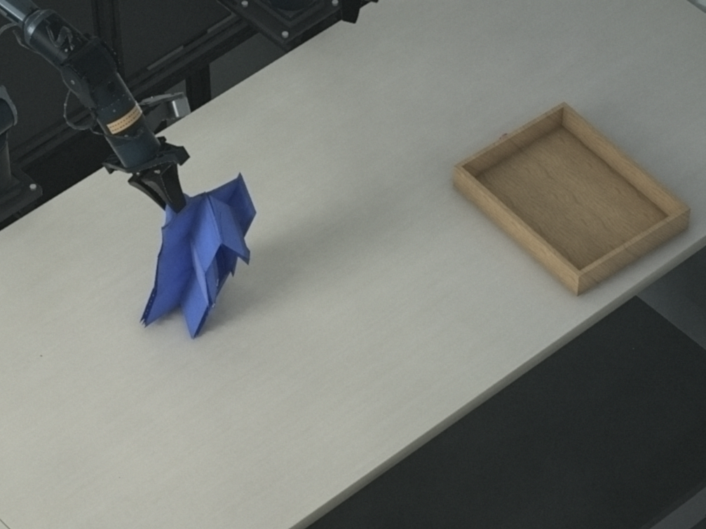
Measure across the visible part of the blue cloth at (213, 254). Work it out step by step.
True size ≈ 12.2 cm
Endpoints: (162, 243), (248, 263)
Size in the image = √((248 − 162)² + (263 − 243)²) = 88 px
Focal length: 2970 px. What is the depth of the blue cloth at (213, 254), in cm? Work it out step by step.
Distance = focal length × true size ÷ size in the image = 2970 × 12.2 ÷ 88 = 411.8 cm
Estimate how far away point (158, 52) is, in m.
4.601
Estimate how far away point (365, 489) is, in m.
4.962
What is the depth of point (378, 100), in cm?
449.9
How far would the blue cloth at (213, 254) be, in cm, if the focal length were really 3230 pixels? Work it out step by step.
Distance = focal length × true size ÷ size in the image = 3230 × 12.2 ÷ 88 = 447.8 cm
